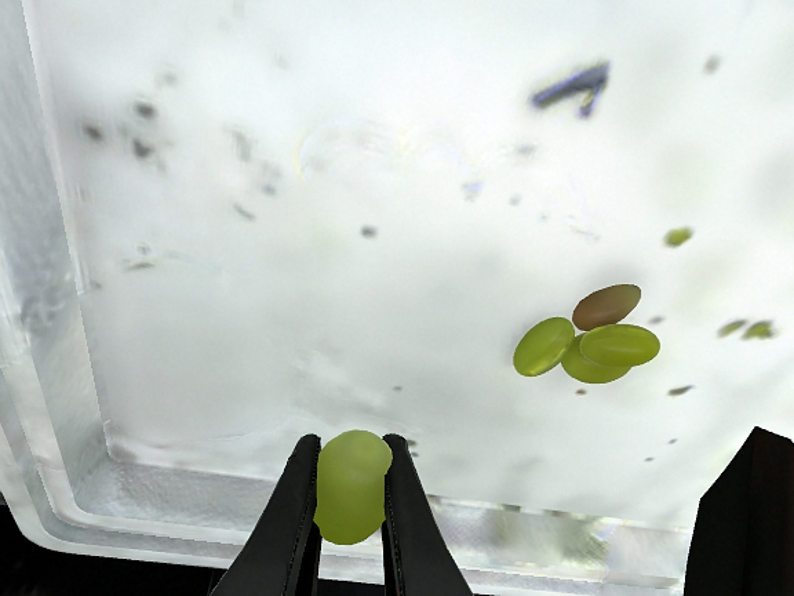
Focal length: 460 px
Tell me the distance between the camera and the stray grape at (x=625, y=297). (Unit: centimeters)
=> around 16.4 cm
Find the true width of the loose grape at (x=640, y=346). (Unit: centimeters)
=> around 1.5 cm
